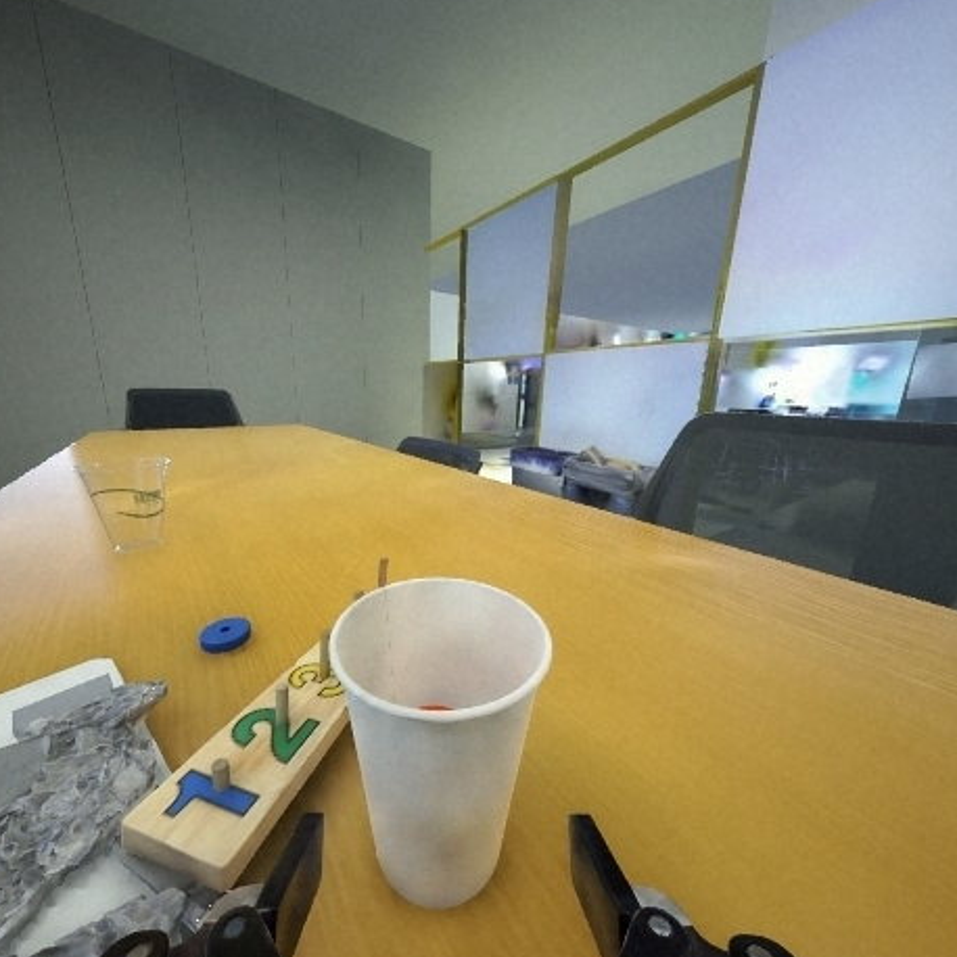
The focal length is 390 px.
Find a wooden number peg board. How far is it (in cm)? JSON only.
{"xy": [235, 769], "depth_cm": 18.5}
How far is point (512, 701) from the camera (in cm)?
12.4
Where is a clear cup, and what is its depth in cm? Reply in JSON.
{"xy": [141, 479], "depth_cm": 46.5}
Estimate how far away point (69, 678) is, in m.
0.267
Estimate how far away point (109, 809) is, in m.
0.176
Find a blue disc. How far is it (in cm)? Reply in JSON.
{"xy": [235, 632], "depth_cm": 31.7}
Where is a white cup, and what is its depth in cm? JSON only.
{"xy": [477, 657], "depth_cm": 20.1}
